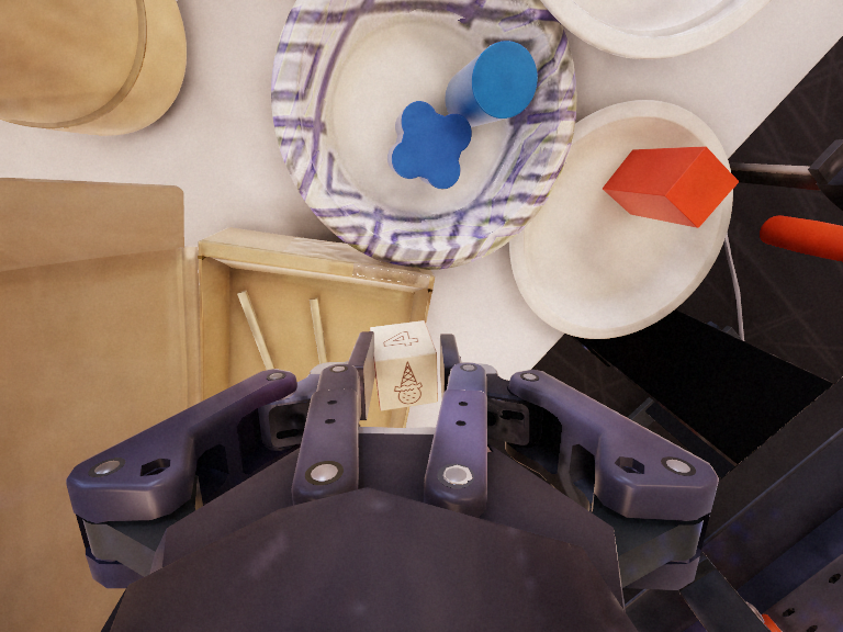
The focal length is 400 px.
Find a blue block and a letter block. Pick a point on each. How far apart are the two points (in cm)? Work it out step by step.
Blue block: pixel (506, 72), depth ≈ 17.2 cm
Letter block: pixel (396, 379), depth ≈ 17.5 cm
Offset in the image plane ≈ 14.0 cm
Depth offset = 17.5 - 17.2 = 0.3 cm
Distance = √(offset in the image plane² + depth offset²) = √(14.0² + 0.3²) = 14.0 cm
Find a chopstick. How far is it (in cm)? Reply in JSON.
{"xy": [316, 307], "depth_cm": 25.6}
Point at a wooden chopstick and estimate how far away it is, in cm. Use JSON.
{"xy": [243, 295], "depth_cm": 24.8}
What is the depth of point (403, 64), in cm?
22.0
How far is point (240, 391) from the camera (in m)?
0.116
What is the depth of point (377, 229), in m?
0.222
